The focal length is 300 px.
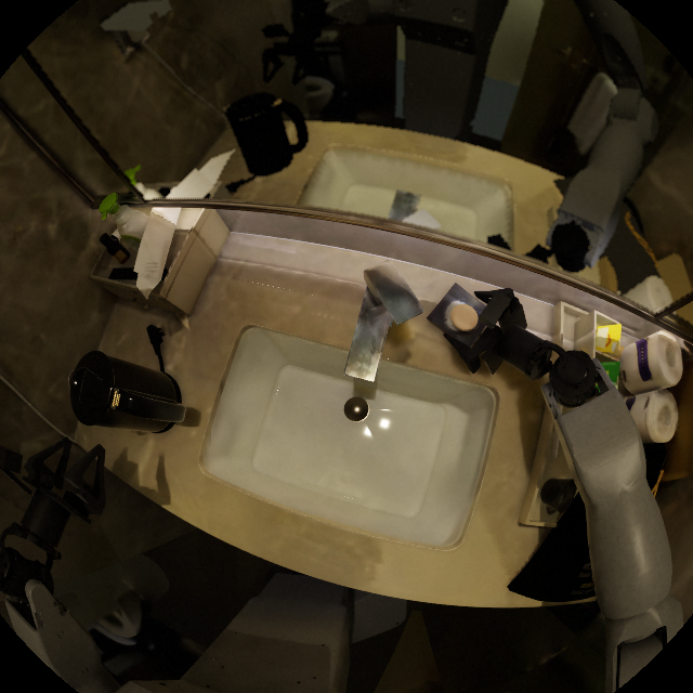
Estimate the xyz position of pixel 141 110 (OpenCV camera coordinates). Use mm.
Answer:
(-229, -263, 207)

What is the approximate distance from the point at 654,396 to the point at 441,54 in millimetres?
569

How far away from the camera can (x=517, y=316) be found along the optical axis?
0.396 metres

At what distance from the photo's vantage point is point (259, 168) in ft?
0.956

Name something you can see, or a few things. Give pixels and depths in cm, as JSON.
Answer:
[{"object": "dark soap dish", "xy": [461, 297], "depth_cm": 49.6}, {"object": "white strip", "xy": [152, 249], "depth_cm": 43.4}, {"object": "electric kettle", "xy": [102, 376], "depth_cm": 33.1}]

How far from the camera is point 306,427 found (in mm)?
619

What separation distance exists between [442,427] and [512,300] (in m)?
0.300

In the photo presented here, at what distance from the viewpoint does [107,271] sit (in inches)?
19.31

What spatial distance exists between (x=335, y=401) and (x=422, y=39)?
0.606 m

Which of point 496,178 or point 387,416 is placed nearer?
point 496,178

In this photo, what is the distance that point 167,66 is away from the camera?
0.155 m

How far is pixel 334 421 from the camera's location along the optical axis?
0.620 meters

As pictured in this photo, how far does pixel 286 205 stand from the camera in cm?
35.1

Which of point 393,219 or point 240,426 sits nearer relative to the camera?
point 393,219

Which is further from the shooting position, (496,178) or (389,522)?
(389,522)

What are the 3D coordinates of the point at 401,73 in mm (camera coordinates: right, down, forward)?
(39, -197, 151)

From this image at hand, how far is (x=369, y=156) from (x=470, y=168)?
94 millimetres

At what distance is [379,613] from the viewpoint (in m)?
0.678
